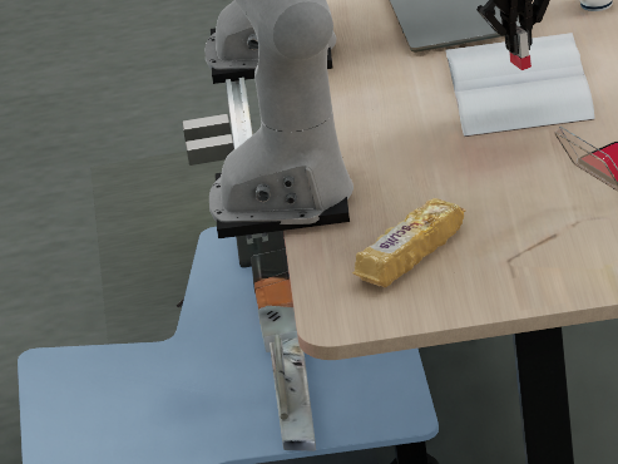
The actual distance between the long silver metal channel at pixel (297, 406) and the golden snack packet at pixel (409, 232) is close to 2 ft.
